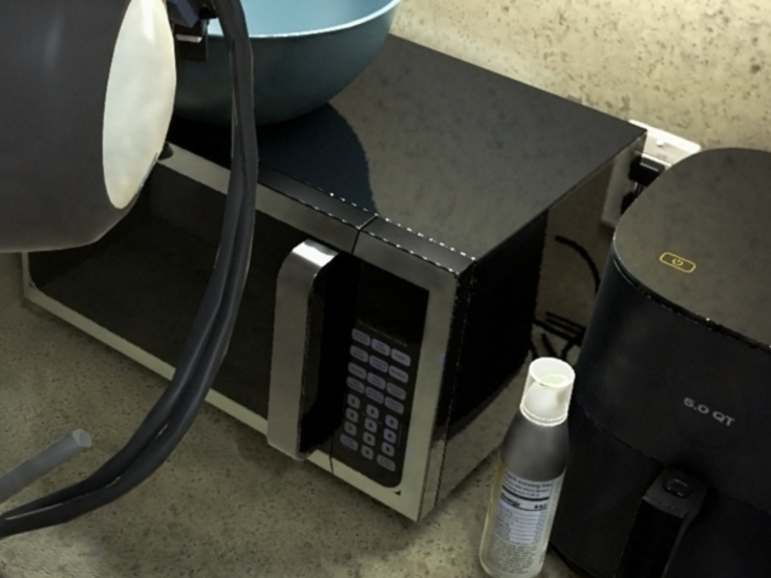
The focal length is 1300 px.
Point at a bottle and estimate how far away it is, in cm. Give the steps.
Pixel: (525, 502)
Edges: (492, 490), (556, 503)
Span in pixels = √((556 − 492)² + (503 − 490)²) = 65 px
Physical span ≈ 5.2 cm
Distance = focal length × physical span ÷ span in pixels = 1300 × 5.2 ÷ 65 = 104.0 cm
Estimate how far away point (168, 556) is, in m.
1.07
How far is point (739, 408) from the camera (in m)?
0.92
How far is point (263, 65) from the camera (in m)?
1.01
